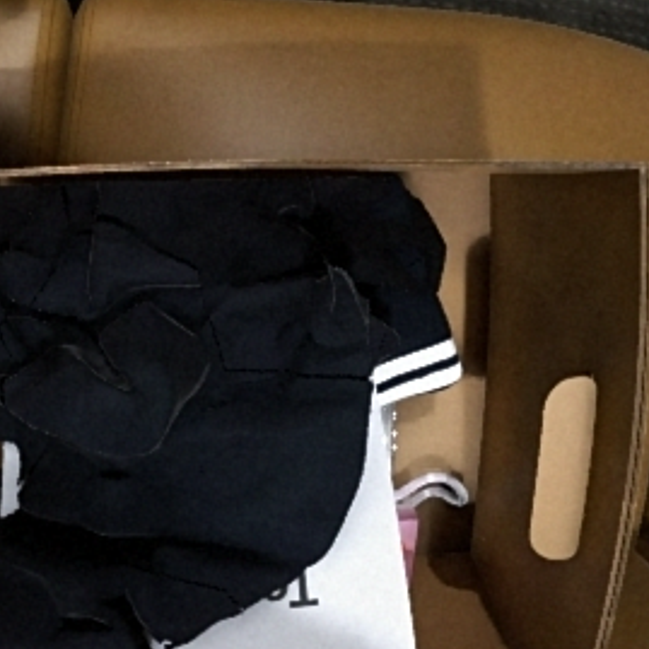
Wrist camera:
Input: Quick one: depth of the white flat box at pixel <324, 645>? Reply in plain English.
Output: That's 384 millimeters.
Input: For the log: distance between the dark clothing at pixel <256, 375> and the spot at pixel <493, 529>? Reply in plain English.
Output: I'd say 250 millimeters.
Input: Which of the spot at pixel <153, 413> and the spot at pixel <276, 394> is at the front, depth-wise? Reply in plain English.
Output: Looks like the spot at pixel <153, 413>.
Input: Find the depth of the dark clothing at pixel <256, 375>. Reply in plain English.
Output: The camera is 411 millimeters from the dark clothing at pixel <256, 375>.
Input: Give the depth of the spot at pixel <191, 577> relative to the camera. Reply in plain English.
Output: Maybe 388 millimeters.
Input: Let me check the distance from the white flat box at pixel <324, 645> to the spot at pixel <276, 394>. Reply in plain English.
Output: Just about 141 millimeters.
Input: Who is nearer to the camera, the spot at pixel <372, 199> or the spot at pixel <92, 611>? Reply in plain English.
Output: Pretty sure it's the spot at pixel <92, 611>.
